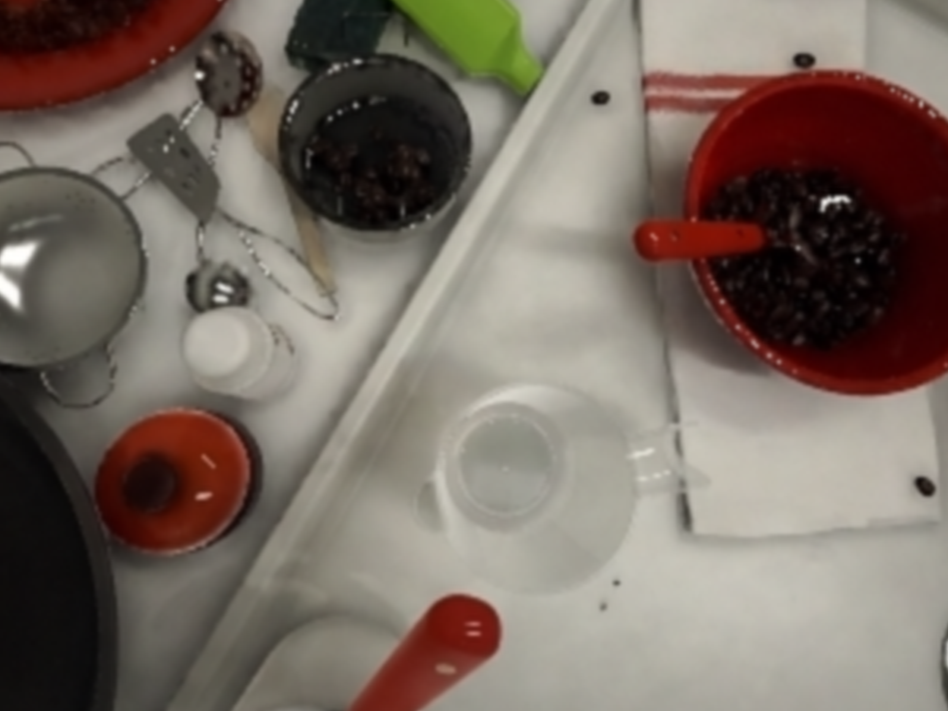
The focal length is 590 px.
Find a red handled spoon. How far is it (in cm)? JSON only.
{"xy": [649, 248], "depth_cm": 24.0}
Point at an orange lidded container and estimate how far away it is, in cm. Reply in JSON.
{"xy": [172, 494], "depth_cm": 25.4}
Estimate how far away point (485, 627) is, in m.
0.129
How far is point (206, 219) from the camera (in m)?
0.317
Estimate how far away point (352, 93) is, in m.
0.335
